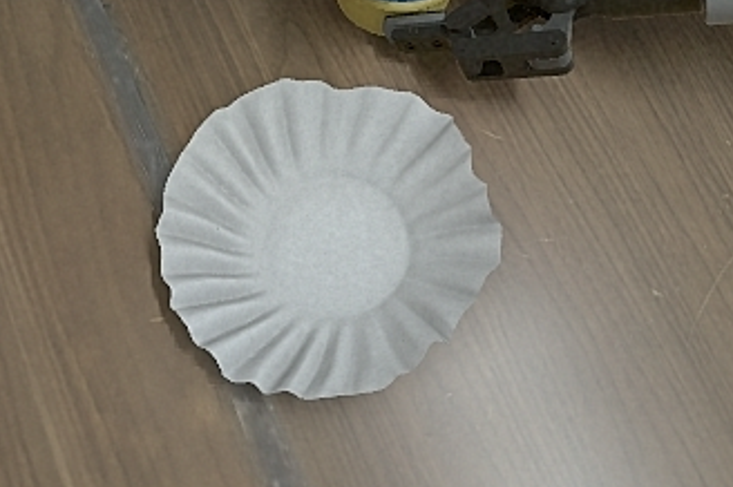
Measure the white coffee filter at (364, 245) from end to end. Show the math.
Actual size ≈ 17.4 cm
Edge pixels: (159, 223), (500, 260)
Size in pixels = √((500 - 159)² + (260 - 223)²) = 343 px
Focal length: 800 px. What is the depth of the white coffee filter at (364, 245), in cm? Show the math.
Distance = focal length × actual size / size in pixels = 800 × 17.4 / 343 = 40.6 cm
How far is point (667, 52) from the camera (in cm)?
48.2
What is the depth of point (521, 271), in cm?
44.1
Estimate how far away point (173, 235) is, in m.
0.409
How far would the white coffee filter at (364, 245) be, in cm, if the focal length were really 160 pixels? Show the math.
Distance = focal length × actual size / size in pixels = 160 × 17.4 / 343 = 8.1 cm
